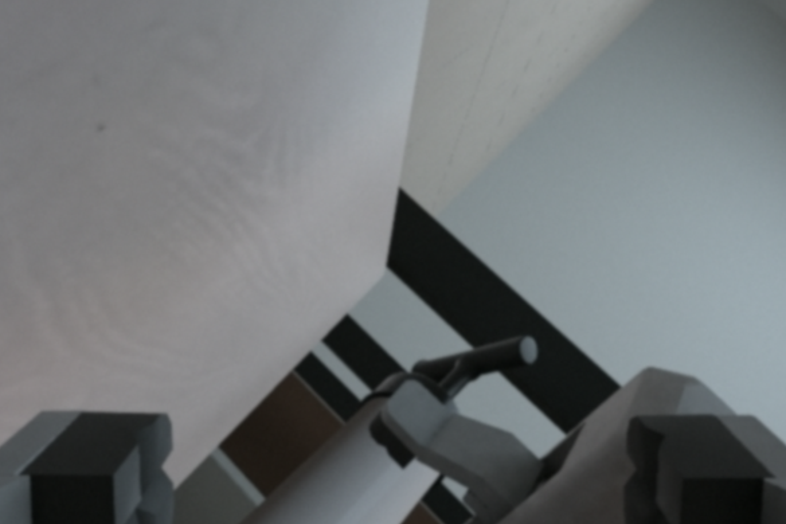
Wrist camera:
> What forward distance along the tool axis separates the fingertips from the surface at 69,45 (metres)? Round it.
0.15 metres
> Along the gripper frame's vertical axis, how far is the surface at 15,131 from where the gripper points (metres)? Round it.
up 0.03 metres
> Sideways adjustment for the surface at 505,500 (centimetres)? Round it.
right 3 centimetres
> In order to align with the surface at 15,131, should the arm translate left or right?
left
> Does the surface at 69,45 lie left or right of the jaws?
left
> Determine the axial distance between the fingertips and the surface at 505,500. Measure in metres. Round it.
0.10 metres
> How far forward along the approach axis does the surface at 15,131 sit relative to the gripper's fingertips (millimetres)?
156 millimetres
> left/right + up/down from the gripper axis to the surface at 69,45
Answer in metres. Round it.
left 0.11 metres / up 0.06 metres
